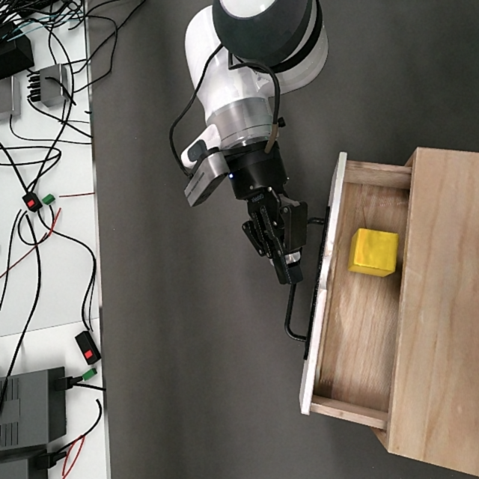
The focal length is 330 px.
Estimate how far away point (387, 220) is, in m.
0.48
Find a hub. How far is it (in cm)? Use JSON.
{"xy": [51, 88], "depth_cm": 77.2}
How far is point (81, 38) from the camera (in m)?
0.83
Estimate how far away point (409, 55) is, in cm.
67.0
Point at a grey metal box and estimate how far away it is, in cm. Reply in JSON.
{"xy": [40, 414], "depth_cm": 56.7}
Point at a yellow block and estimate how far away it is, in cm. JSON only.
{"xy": [382, 254], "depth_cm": 41.7}
